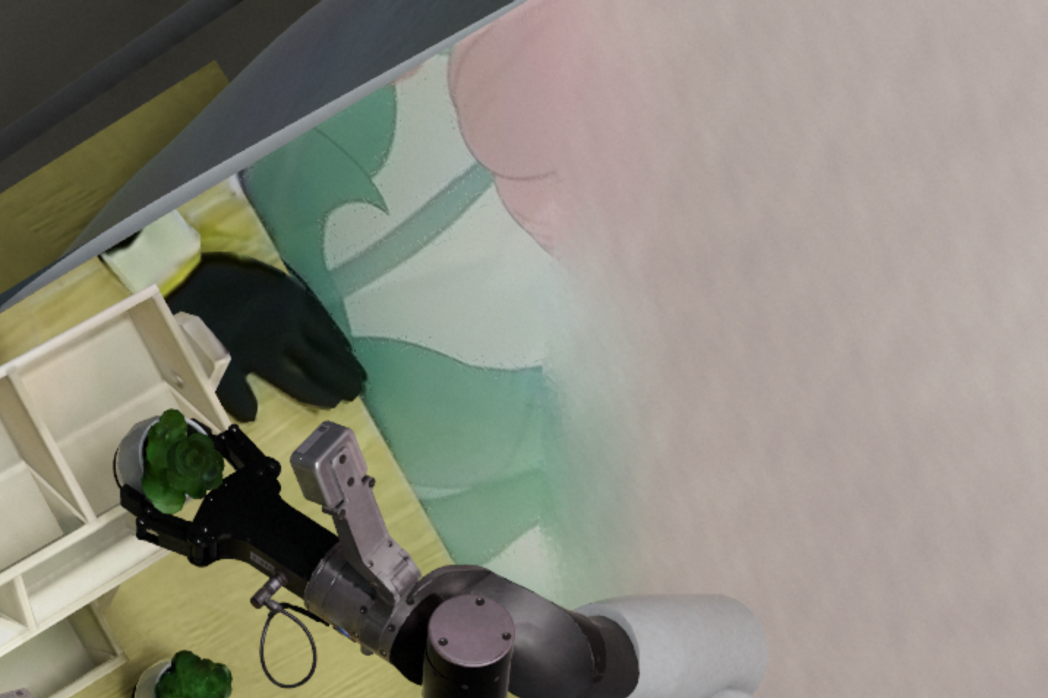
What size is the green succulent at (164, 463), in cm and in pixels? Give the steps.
Physical span ≈ 6.6 cm
Endpoints: (135, 423), (191, 500)
Span in the image = √((191 − 135)² + (500 − 423)²) = 95 px
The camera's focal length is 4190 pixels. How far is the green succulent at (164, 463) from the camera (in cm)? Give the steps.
Depth = focal length × physical span ÷ span in the image = 4190 × 6.6 ÷ 95 = 291.1 cm
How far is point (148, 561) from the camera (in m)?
3.09
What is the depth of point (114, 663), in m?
3.22
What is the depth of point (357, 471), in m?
2.73
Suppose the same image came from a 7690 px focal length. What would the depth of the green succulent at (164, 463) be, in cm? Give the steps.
Depth = focal length × physical span ÷ span in the image = 7690 × 6.6 ÷ 95 = 534.3 cm
